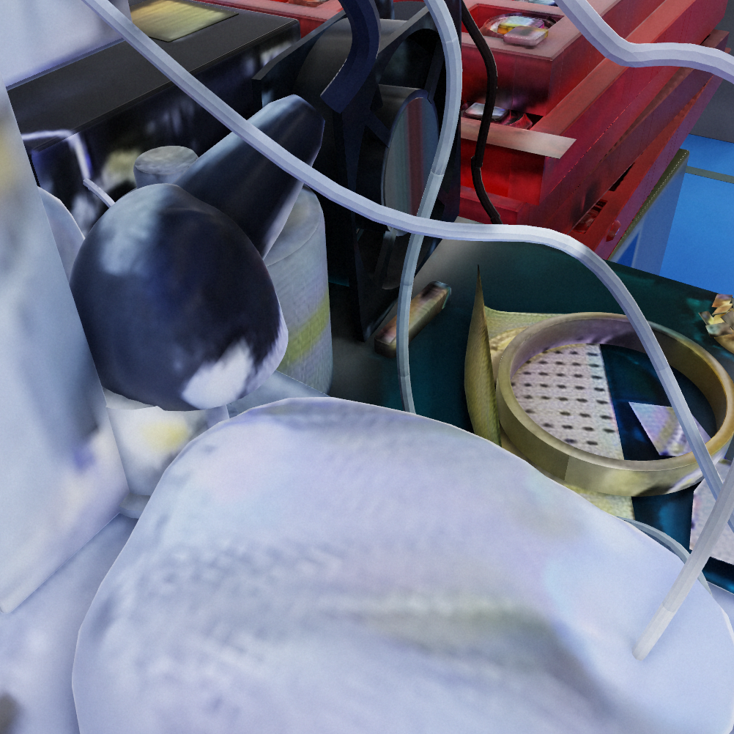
In terms of distance from the camera, by what margin does pixel (487,17) exceed the white cable at (259,139)? Reply in plain English.

From the viewpoint, pixel (487,17) is farther than the white cable at (259,139) by approximately 42.2 cm.

What's the range from the camera to pixel (716,461)? Reply in plain English.

The camera is separated from pixel (716,461) by 28.9 cm.

From where this photo was taken, how far away is pixel (498,505)? Reply in plain English.

Pixel (498,505) has a depth from the camera of 15.1 cm.

Find the distance between pixel (505,133) and the white cable at (259,139). Reply in plain English.

A string stretched from pixel (505,133) to the white cable at (259,139) would measure 37.6 cm.

